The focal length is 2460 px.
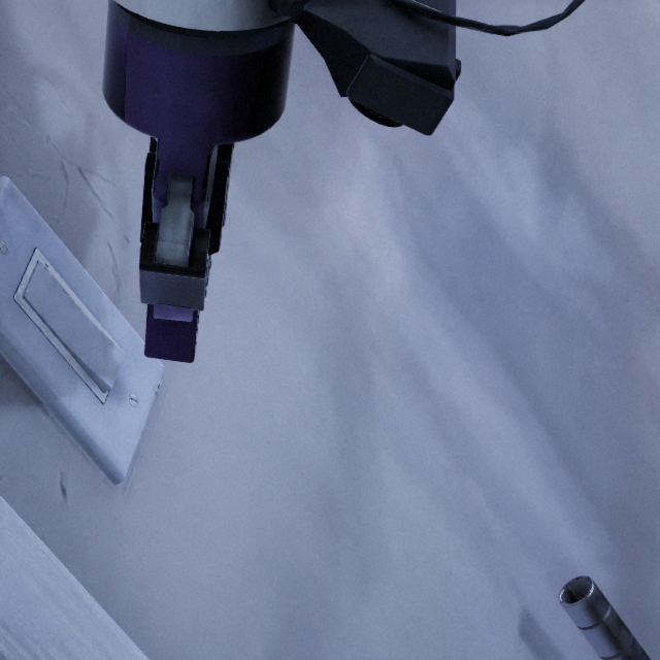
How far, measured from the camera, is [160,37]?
94.4 cm

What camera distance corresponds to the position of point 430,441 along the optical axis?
4.409 ft

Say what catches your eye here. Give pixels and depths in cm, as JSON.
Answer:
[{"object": "white light switch rocker", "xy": [88, 352], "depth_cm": 107.5}]

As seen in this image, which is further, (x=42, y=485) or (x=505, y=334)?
(x=505, y=334)

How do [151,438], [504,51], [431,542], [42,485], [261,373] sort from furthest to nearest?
[504,51]
[431,542]
[261,373]
[151,438]
[42,485]

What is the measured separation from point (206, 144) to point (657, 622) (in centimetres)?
65.1

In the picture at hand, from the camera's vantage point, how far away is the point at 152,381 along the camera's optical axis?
1116 millimetres

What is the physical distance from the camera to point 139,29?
948 millimetres

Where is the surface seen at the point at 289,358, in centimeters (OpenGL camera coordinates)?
(-2.1, -1.4, -124.4)

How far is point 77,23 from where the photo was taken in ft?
3.876

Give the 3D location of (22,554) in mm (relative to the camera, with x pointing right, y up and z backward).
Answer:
(-123, -90, -988)

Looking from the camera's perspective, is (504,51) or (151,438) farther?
(504,51)

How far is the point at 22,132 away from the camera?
1.109 meters

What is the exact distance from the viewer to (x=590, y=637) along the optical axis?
134.9cm

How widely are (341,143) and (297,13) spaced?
43.9 cm

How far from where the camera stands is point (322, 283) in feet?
4.267

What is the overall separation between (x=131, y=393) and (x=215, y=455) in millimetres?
73

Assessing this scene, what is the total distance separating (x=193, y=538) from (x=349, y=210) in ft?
0.970
